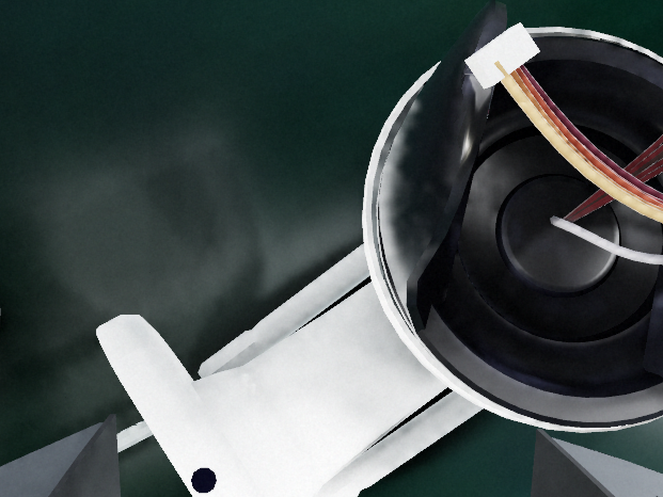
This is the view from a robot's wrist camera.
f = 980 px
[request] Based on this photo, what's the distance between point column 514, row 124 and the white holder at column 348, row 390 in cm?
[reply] 7.3
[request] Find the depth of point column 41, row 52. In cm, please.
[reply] 28.6
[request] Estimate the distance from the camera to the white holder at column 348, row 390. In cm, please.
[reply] 23.4
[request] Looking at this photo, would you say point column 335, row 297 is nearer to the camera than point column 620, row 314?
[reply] no
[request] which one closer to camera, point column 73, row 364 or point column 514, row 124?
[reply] point column 514, row 124
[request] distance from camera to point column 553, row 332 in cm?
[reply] 22.0
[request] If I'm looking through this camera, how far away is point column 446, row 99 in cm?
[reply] 15.7
